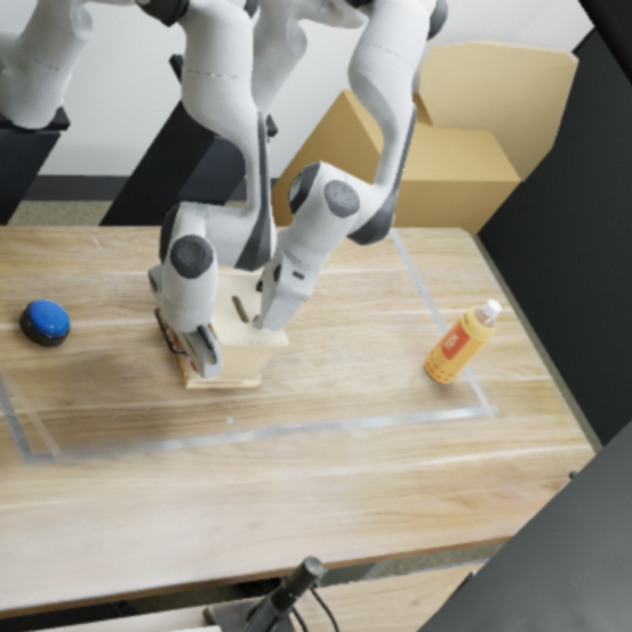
* **real distance the blue button at x=37, y=319 to the surface at x=201, y=29:** 0.56 m
* **the orange drink bottle at x=457, y=338 range from camera:** 3.54 m
* **closer one (the surface at x=413, y=561, the surface at x=386, y=604):** The surface at x=386, y=604
* **deeper of the blue button at x=37, y=319 and the surface at x=123, y=124:** The surface at x=123, y=124
* **the orange drink bottle at x=457, y=338 to the surface at x=123, y=124 straight line:** 1.38 m
* **the surface at x=527, y=425 depth:** 3.68 m
